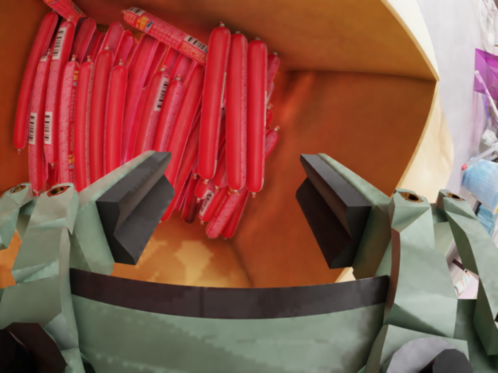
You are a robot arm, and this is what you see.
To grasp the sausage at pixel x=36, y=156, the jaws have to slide left.
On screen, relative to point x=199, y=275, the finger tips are higher.
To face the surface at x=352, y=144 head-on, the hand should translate 3.1 inches right and 0.2 inches up.
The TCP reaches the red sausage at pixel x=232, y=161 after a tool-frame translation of 0.2 inches left, 0.8 inches down and 3.3 inches forward.
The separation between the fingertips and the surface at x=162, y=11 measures 6.7 inches.
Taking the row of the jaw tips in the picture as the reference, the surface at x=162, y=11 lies above it.
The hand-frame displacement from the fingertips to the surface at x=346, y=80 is 3.4 inches right, 2.0 inches up and 2.9 inches forward.
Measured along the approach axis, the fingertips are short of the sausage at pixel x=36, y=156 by 2.2 inches.
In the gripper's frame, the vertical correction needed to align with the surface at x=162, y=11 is 4.7 inches up.
